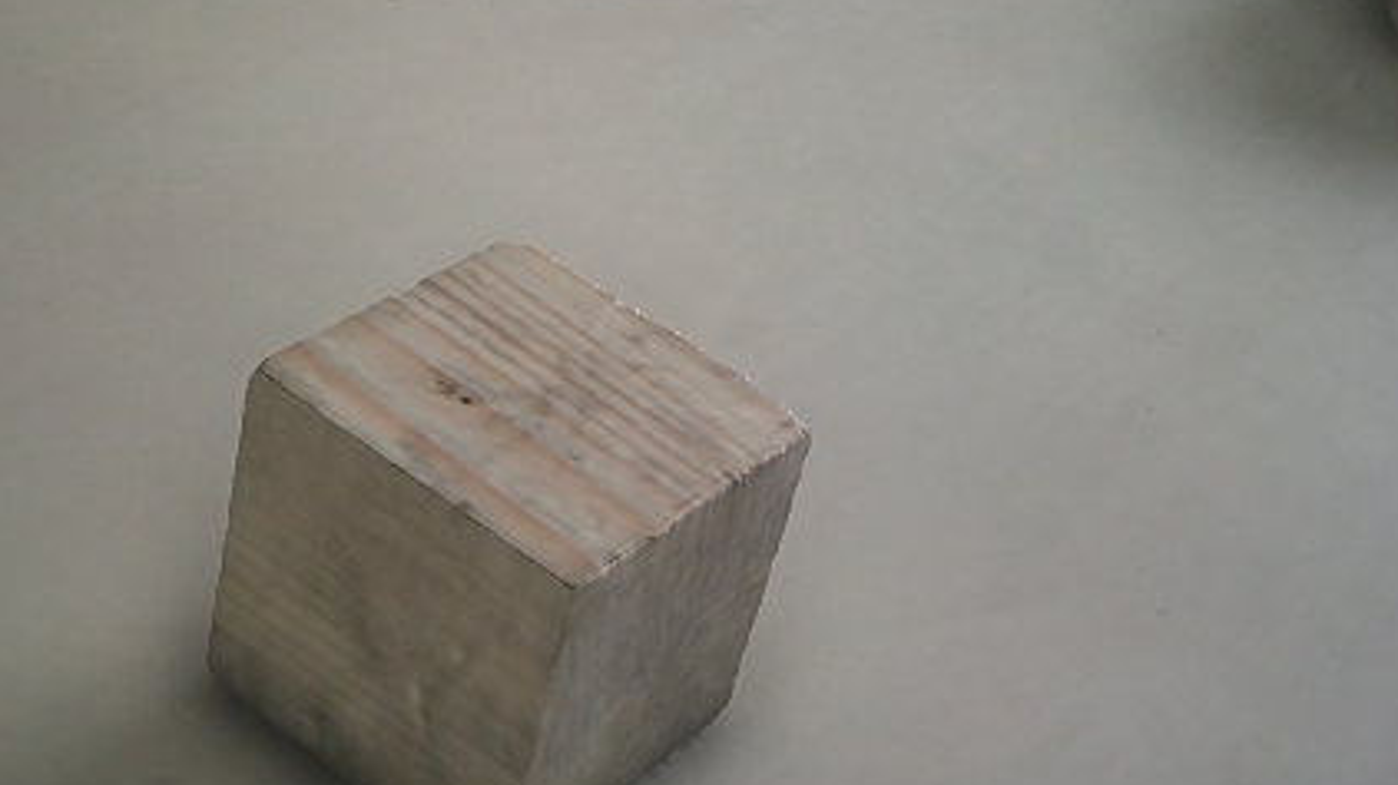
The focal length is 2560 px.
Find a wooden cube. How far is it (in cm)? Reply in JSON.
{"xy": [571, 524], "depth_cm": 28.4}
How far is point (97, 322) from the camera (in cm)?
37.8
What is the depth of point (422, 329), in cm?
30.7
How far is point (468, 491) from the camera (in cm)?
28.5
